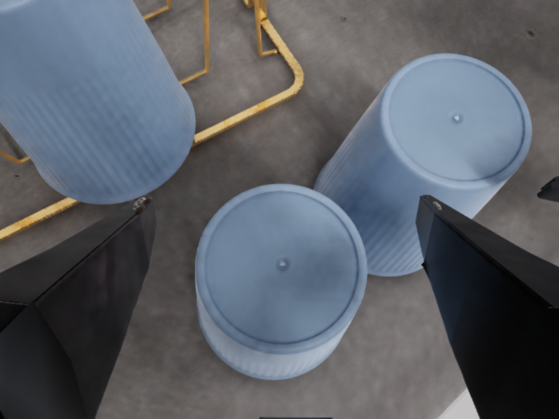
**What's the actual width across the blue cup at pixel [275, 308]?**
approx. 0.055 m

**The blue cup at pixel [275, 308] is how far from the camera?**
approx. 0.142 m

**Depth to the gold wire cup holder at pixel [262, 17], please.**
approx. 0.293 m

